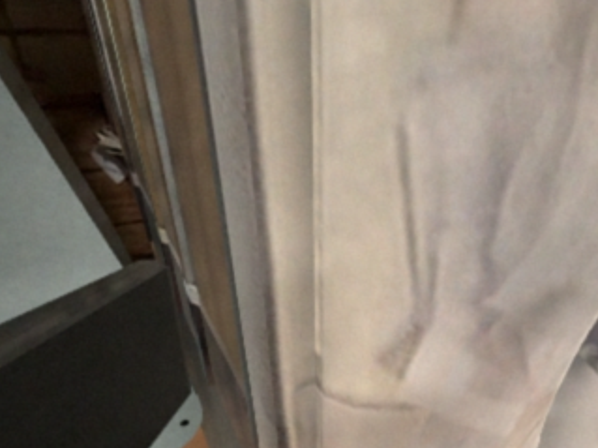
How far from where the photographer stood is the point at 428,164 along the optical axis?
0.316 ft

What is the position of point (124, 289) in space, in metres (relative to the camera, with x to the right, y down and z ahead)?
(-0.027, 0.013, 0.081)

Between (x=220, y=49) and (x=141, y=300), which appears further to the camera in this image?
(x=220, y=49)

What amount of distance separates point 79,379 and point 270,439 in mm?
106

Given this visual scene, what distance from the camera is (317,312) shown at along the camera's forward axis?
5.13 inches

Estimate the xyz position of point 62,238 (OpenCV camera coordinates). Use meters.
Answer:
(-0.216, 0.028, 0.491)

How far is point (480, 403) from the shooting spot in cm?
13.1

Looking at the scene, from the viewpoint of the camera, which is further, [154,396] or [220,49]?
[220,49]

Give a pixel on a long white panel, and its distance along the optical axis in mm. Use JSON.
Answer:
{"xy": [559, 81], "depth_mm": 90}

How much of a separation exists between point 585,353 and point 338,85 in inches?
6.00

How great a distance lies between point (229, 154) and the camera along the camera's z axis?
0.397 ft

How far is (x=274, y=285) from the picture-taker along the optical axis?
12.7cm

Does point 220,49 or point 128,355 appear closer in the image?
point 128,355

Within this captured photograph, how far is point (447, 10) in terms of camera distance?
0.087 meters

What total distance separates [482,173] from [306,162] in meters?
0.041

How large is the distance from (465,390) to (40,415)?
11.2 cm

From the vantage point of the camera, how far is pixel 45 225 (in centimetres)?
48.2

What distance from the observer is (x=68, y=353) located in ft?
0.211
